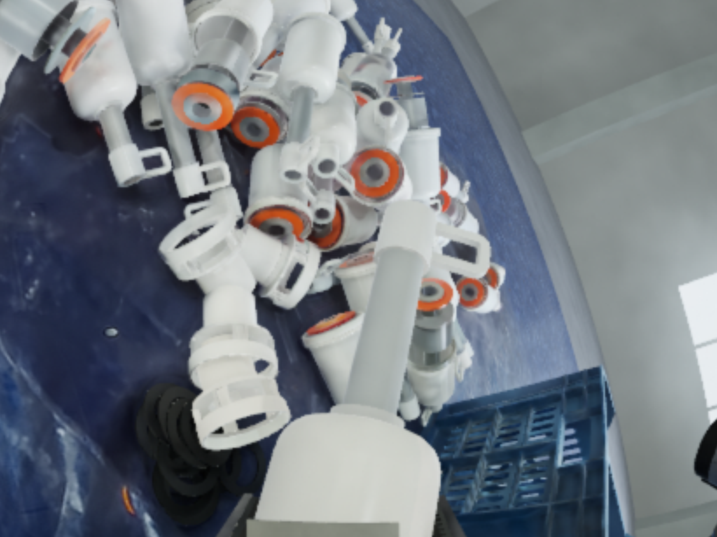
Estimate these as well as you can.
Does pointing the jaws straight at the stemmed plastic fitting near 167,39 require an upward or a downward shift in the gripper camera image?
Up
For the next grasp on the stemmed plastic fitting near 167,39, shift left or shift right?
Left
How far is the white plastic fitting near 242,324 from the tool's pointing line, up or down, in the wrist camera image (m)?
0.066 m up
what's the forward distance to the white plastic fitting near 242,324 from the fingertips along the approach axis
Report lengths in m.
0.202 m
